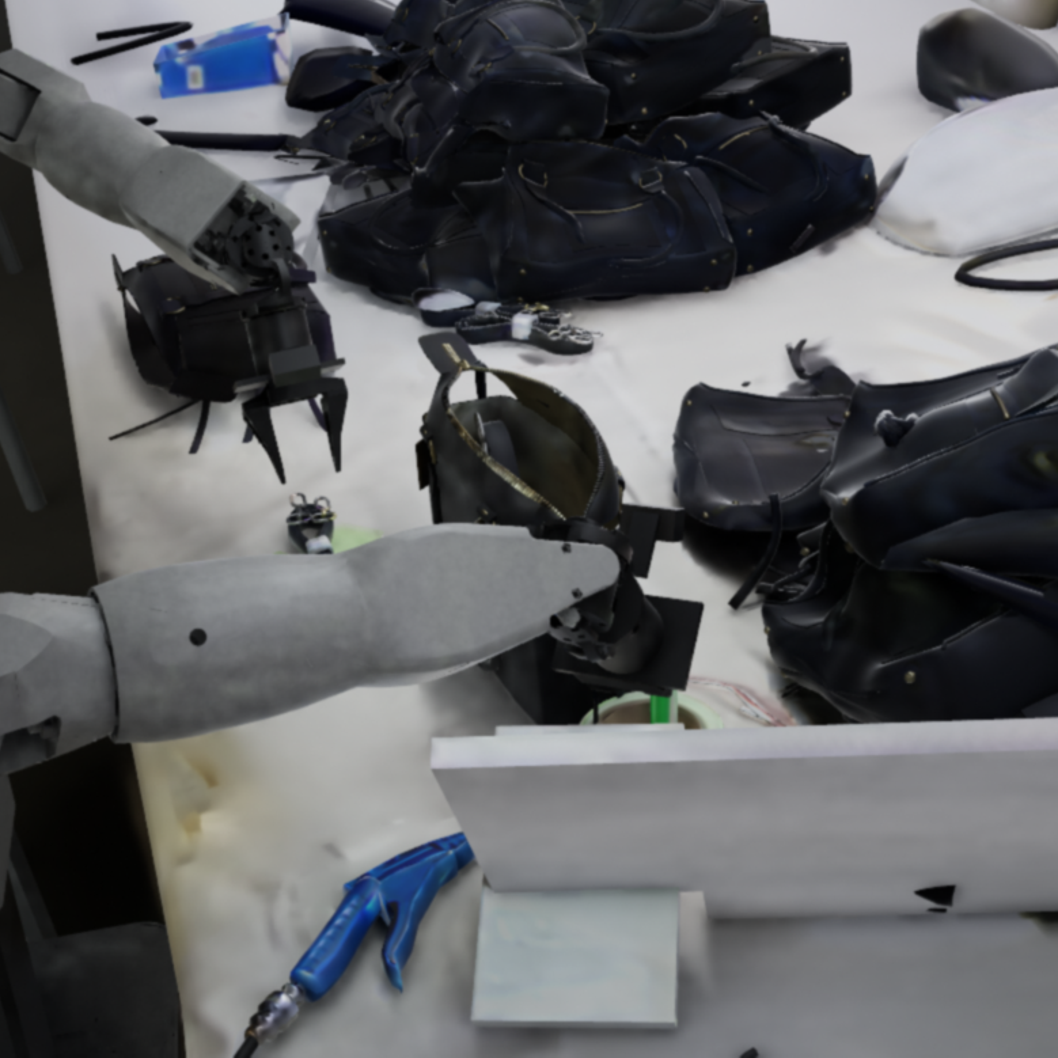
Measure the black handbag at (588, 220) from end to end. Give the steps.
Real size ≈ 30.5 cm
Edge pixels: (476, 224), (723, 217)
Size in the image = √((723 - 476)² + (224 - 217)²) = 247 px
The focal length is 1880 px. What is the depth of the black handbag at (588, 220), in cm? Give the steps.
Distance from the camera = focal length × real size / size in the image = 1880 × 30.5 / 247 = 232.1 cm
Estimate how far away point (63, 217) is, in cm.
281.4
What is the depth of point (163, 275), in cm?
226.0
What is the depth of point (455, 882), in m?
1.373
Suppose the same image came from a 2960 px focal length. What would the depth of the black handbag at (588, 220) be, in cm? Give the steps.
Distance from the camera = focal length × real size / size in the image = 2960 × 30.5 / 247 = 365.5 cm
